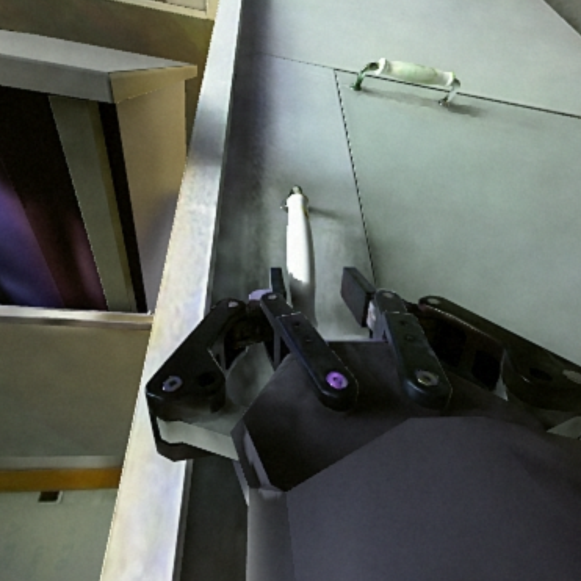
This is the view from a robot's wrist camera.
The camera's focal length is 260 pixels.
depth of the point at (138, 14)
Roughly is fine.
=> 15 in.
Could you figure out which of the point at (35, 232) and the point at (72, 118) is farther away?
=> The point at (35, 232).
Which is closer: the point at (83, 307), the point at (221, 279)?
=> The point at (221, 279).
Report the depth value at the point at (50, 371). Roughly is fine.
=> 13 in.
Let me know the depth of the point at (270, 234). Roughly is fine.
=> 8 in.
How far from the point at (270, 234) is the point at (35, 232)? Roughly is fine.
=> 9 in.
